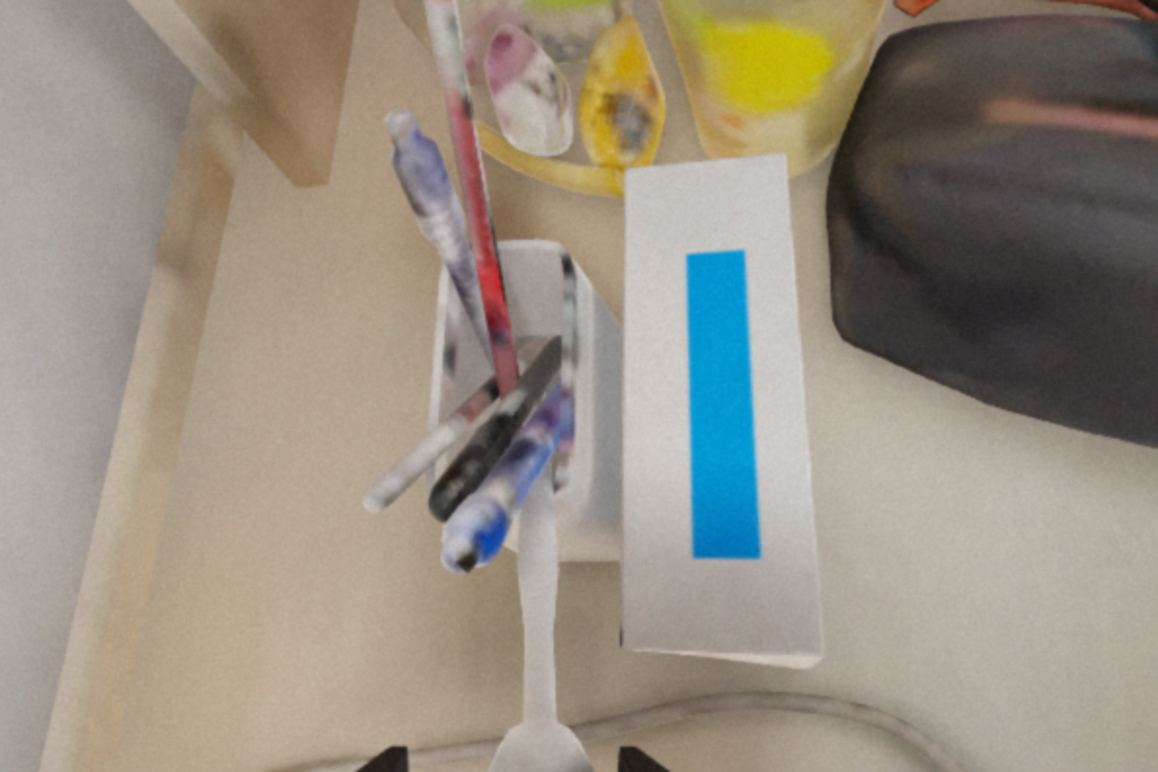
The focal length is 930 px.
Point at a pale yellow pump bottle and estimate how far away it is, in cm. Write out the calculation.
Pixel: (825, 4)
Edges: (668, 32), (882, 16)
Size in pixels = sqrt((882 - 668)^2 + (32 - 16)^2) = 215 px
Real size: about 7.0 cm
Depth = focal length * real size / size in pixels = 930 * 7.0 / 215 = 30.3 cm
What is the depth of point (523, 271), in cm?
30.5
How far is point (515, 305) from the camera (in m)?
0.336
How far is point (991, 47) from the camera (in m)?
0.280
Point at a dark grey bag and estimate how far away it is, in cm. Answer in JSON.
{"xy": [1137, 207], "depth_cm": 24.1}
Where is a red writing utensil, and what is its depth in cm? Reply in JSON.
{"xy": [439, 28], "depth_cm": 25.4}
